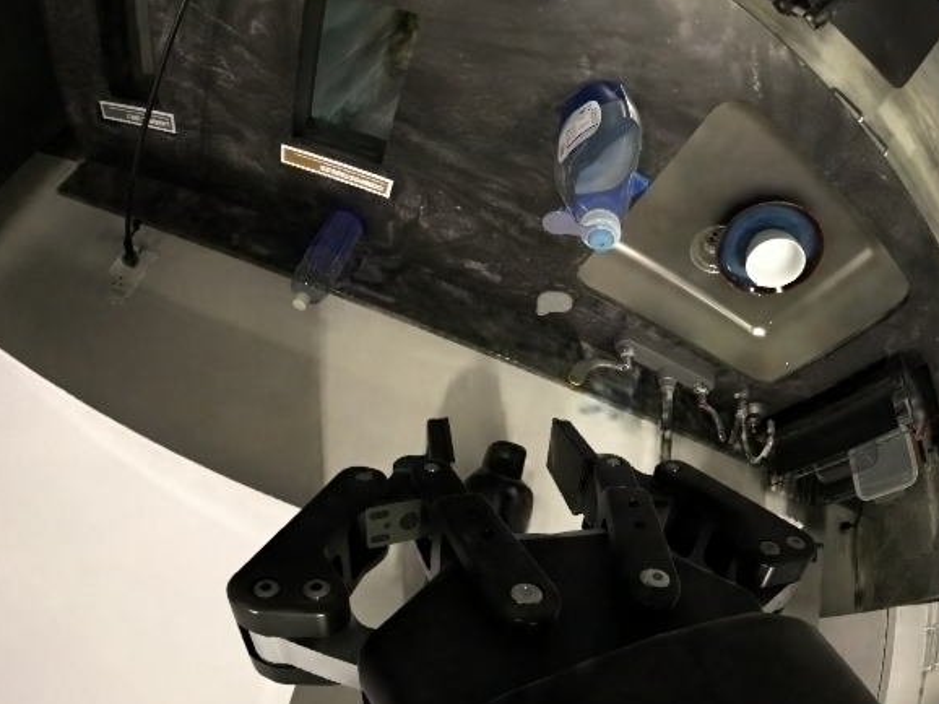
**What's the depth to the dish soap bottle seen at [606, 109]? (in metres)**
The range from the camera to the dish soap bottle seen at [606, 109] is 0.329 m.

**vertical gripper-frame offset to the dish soap bottle seen at [606, 109]? (in metres)**
In the gripper frame, the vertical correction needed to align with the dish soap bottle seen at [606, 109] is 0.217 m up.

**The point at [460, 64] relative to the end effector axis, up/down, as seen from the wrist camera? (in metres)**
In the gripper's own frame, the point at [460, 64]'s up/down displacement from the approach line is 0.297 m up.

**How far is the point at [208, 548] from where the fingertips are? (in metres)**
The gap from the gripper tips to the point at [208, 548] is around 0.178 m.

**is the dish soap bottle seen at [606, 109] left of the jaws**
No

**fingertips to the point at [460, 64], forward component along the tool axis only? (in metres)**
Moving straight along its axis, the tool tip reaches the level of the point at [460, 64] after 0.320 m.

